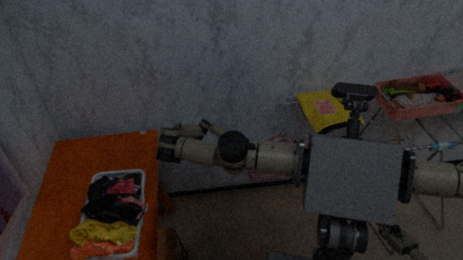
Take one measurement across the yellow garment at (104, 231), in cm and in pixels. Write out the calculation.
Physical size ≈ 25.2 cm
Edge pixels: (68, 234), (136, 229)
Size in the image = √((136 − 68)² + (234 − 229)²) = 68 px
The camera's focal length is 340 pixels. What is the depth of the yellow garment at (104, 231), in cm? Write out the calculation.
Depth = focal length × physical size / size in the image = 340 × 25.2 / 68 = 126.0 cm
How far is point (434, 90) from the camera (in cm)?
185.2
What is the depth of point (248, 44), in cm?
179.4
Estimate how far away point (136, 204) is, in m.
1.44
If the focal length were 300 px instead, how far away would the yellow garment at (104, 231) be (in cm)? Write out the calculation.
Depth = focal length × physical size / size in the image = 300 × 25.2 / 68 = 111.2 cm
